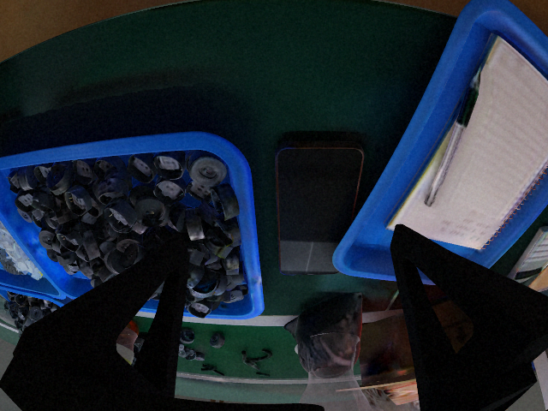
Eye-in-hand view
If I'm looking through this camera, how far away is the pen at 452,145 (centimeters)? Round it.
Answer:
19
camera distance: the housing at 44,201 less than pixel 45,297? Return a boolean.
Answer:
True
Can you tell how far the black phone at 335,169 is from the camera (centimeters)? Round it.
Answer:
22
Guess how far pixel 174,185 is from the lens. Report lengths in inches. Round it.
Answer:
9
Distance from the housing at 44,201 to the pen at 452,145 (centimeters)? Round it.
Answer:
38
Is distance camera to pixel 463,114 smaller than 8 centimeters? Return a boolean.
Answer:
False
